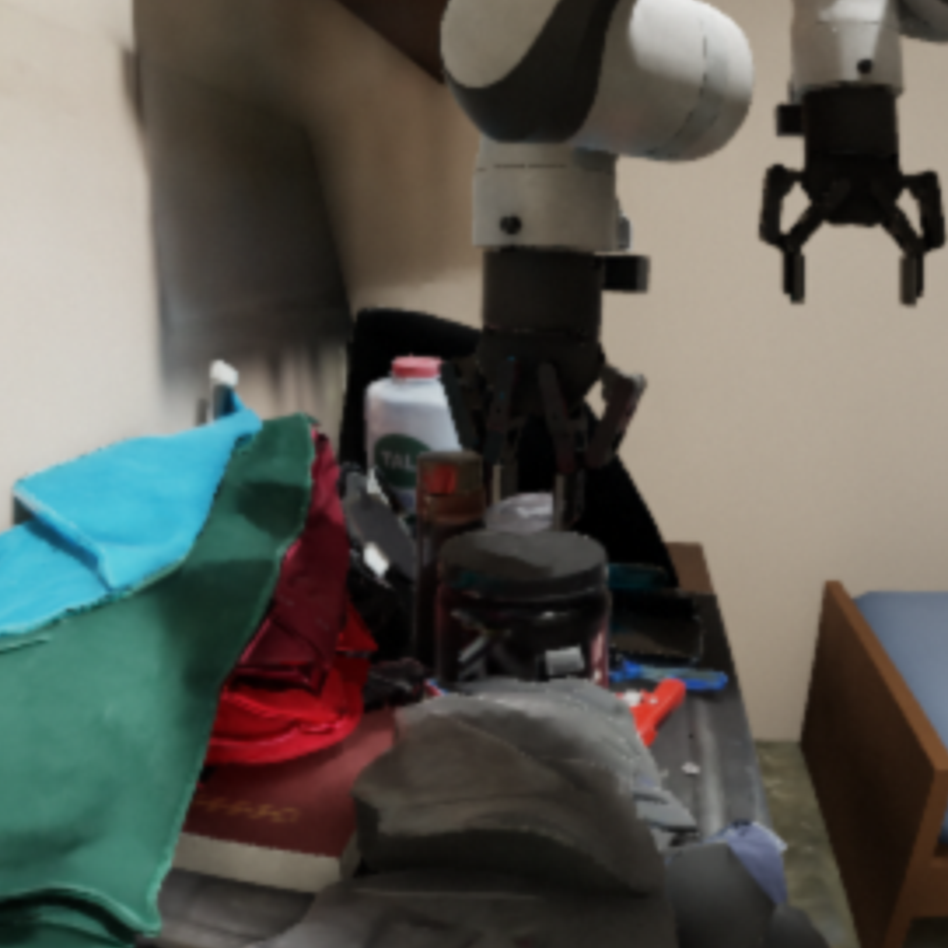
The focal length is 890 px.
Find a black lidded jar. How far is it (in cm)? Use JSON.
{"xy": [467, 655], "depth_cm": 56.8}
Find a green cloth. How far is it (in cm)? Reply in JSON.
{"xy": [75, 792], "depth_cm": 38.0}
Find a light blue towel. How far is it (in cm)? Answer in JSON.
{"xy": [15, 585], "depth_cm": 46.4}
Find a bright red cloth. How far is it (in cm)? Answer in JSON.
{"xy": [264, 729], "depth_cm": 46.4}
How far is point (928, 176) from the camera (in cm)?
58.0
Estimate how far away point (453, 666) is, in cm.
58.0
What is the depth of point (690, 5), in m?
0.413
